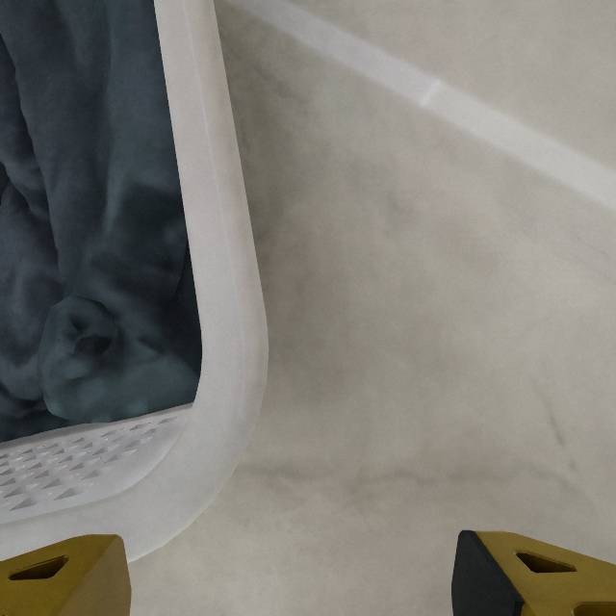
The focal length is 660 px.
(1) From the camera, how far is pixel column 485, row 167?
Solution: about 23.1 centimeters
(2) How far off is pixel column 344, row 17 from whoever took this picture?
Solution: about 25.4 centimeters
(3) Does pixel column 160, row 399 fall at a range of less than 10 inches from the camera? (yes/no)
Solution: yes
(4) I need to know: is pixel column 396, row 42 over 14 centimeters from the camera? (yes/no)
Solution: yes
